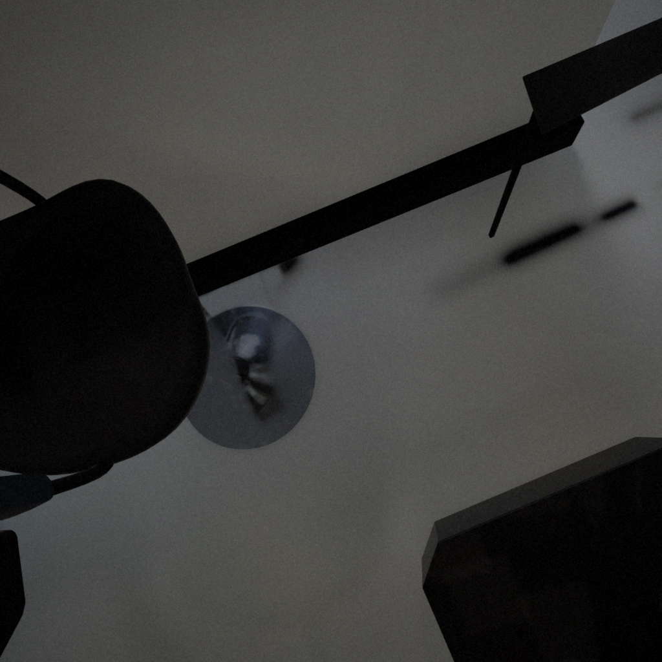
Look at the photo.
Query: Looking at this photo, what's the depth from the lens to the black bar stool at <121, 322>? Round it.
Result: about 0.62m
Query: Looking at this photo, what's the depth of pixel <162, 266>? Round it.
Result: about 0.62m
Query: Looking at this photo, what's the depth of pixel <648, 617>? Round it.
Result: about 0.82m
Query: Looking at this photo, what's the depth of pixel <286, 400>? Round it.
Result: about 1.23m
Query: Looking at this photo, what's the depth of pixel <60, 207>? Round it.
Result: about 0.67m
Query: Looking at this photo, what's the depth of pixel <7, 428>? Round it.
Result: about 0.61m
